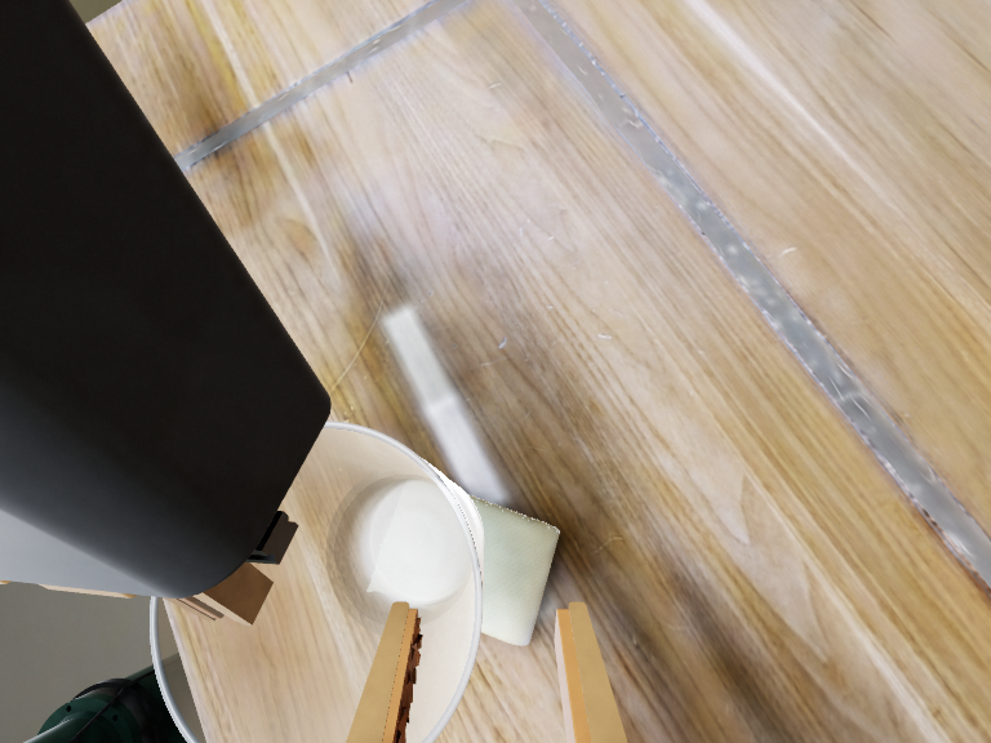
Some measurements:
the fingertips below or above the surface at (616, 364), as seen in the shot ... below
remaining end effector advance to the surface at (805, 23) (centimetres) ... 32.6
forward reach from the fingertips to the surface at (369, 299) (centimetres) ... 25.7
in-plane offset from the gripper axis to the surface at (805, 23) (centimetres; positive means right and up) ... [22.9, 20.6]
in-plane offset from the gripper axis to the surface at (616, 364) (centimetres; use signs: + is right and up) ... [8.3, -1.2]
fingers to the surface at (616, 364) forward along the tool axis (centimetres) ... 20.2
